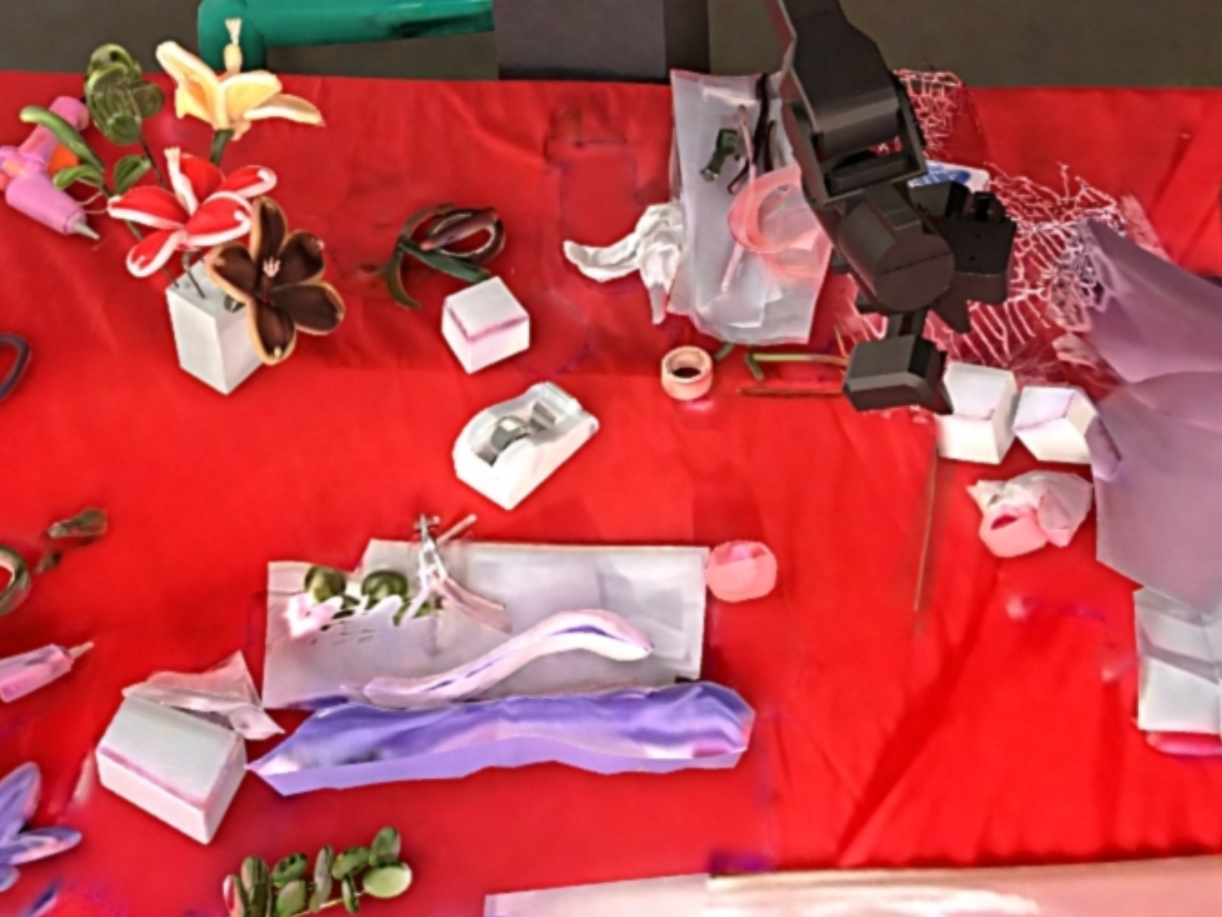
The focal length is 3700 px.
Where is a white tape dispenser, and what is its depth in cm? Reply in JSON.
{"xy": [513, 457], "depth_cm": 260.1}
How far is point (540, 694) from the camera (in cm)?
250.1
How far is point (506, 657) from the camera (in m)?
2.46
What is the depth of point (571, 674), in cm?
251.0
